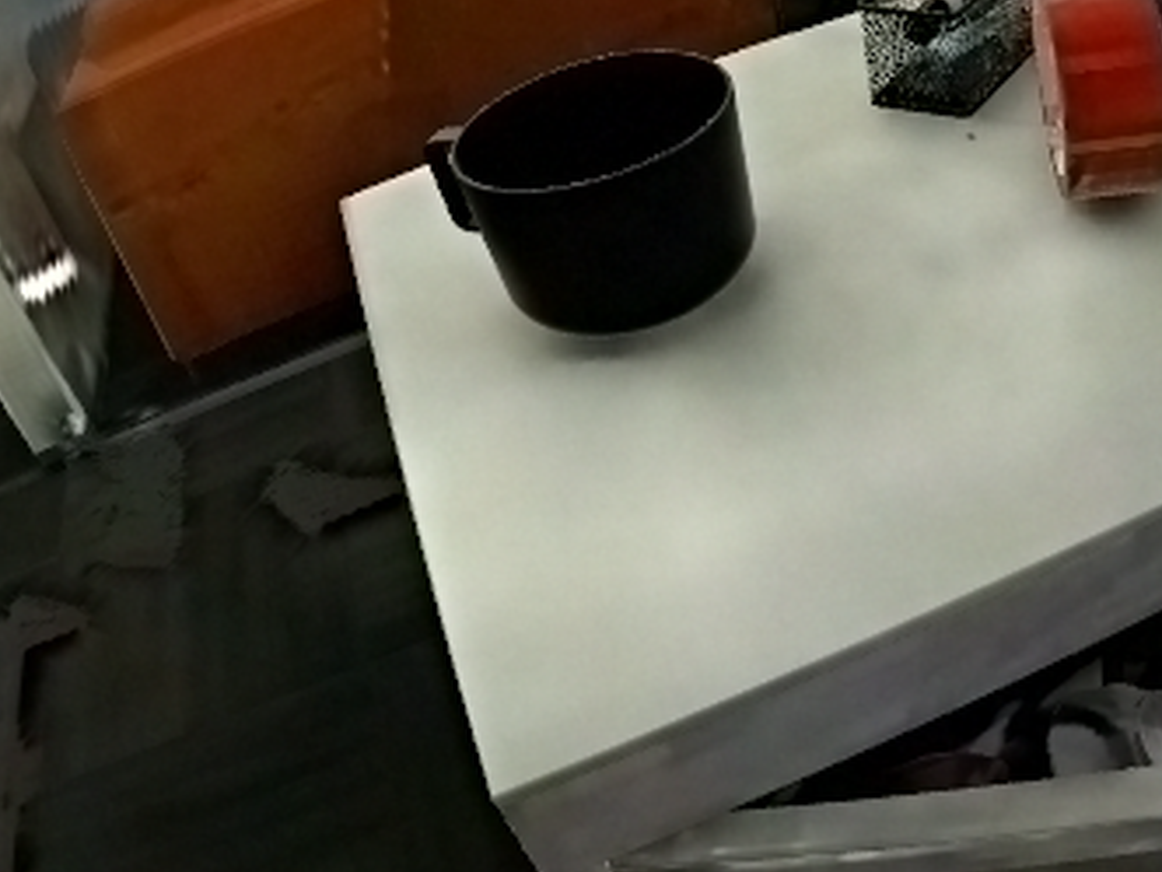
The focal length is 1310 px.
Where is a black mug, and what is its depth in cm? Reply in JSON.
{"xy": [635, 218], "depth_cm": 51.6}
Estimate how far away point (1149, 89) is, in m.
0.506
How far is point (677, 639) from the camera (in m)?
0.435
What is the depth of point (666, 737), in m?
0.410
